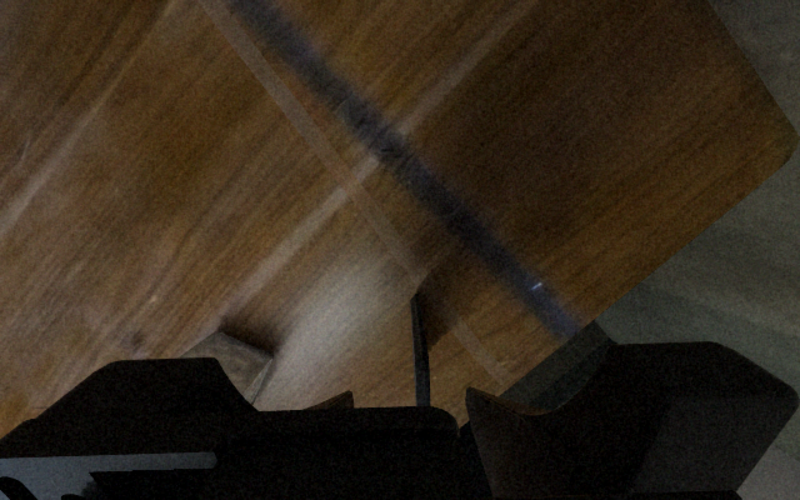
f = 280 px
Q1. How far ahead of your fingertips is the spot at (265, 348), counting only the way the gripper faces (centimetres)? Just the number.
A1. 8.4

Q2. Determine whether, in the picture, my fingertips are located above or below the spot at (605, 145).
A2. below

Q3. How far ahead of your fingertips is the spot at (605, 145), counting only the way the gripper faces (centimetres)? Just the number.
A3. 11.5

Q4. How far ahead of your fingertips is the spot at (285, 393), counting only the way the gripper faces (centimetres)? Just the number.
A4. 7.5

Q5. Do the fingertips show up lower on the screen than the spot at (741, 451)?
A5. no

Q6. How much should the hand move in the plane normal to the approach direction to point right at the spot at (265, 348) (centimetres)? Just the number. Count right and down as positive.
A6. [-12.0, 4.4]

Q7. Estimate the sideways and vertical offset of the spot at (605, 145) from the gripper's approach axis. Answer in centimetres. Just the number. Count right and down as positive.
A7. [14.9, -11.9]

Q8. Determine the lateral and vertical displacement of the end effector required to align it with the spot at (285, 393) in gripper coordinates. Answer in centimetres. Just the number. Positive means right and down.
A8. [-10.6, 8.7]

